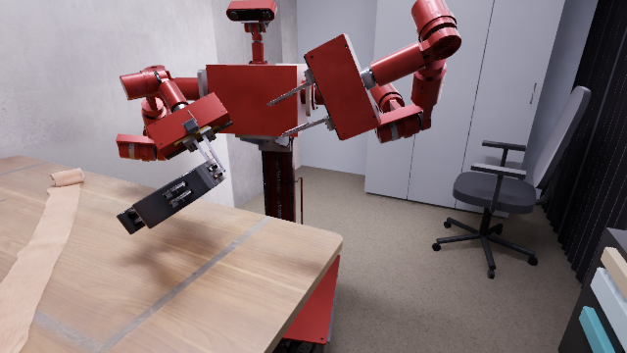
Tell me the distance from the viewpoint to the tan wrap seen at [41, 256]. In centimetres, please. 68.3 centimeters.
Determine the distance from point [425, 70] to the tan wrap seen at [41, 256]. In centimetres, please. 87.8 centimeters.
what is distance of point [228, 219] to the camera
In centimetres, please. 84.1 centimeters.
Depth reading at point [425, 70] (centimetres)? 56.5 centimeters.
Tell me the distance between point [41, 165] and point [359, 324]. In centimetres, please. 156.1 centimeters.
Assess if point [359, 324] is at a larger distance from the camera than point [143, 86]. Yes.
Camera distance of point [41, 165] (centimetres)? 122.9 centimeters.
